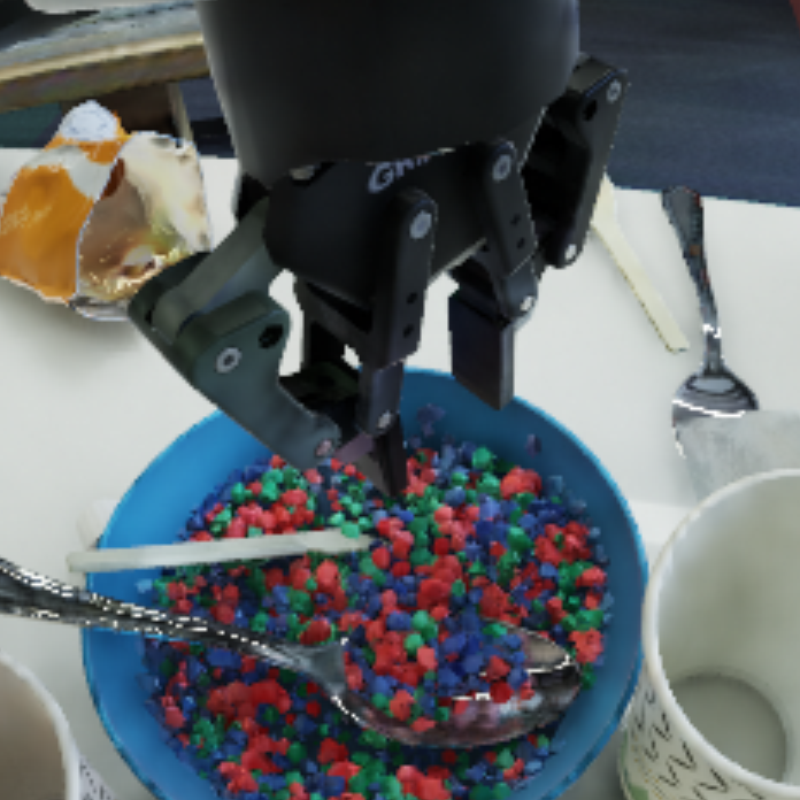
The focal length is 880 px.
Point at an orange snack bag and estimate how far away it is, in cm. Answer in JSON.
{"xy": [115, 201], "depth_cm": 52.6}
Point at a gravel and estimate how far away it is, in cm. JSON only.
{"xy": [453, 581], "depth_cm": 27.2}
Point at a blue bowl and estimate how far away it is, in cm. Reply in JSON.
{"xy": [139, 753], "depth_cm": 23.1}
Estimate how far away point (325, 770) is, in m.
0.244
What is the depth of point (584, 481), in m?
0.275
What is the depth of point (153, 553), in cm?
26.5
